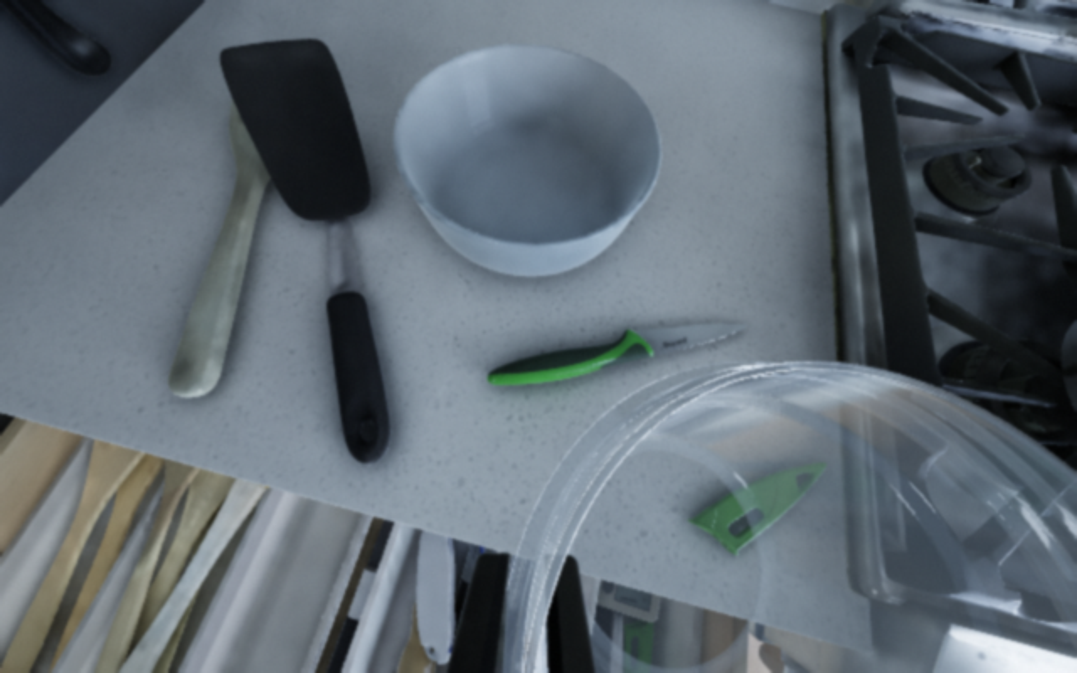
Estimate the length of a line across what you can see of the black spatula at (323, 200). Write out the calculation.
Physical size ≈ 25.4 cm
Endpoints: (271, 42), (385, 386)
Size in pixels = √((385 - 271)² + (386 - 42)²) = 362 px
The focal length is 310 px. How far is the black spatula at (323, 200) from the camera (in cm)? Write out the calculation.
Depth = focal length · physical size / size in pixels = 310 · 25.4 / 362 = 21.8 cm
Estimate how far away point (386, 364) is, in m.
0.22
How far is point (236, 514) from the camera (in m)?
0.28
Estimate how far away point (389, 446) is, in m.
0.20
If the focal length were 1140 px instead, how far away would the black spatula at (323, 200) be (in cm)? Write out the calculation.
Depth = focal length · physical size / size in pixels = 1140 · 25.4 / 362 = 80.0 cm
